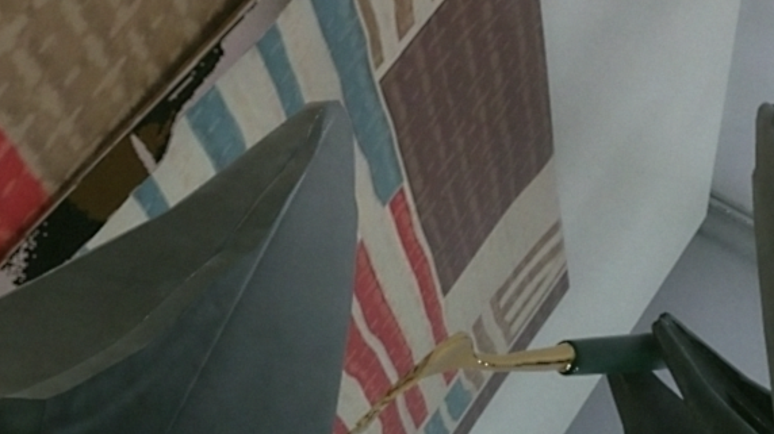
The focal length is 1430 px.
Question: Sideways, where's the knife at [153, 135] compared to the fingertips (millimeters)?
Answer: 96 millimeters to the left

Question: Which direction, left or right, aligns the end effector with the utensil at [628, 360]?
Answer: Right

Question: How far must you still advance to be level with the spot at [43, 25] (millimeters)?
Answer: 102 millimeters

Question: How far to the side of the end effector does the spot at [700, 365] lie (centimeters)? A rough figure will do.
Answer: 5 centimeters to the right

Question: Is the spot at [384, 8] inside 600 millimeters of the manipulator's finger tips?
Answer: Yes

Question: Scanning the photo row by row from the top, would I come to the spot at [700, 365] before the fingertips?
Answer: No

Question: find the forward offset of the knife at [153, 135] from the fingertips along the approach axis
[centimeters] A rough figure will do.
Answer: 11 centimeters

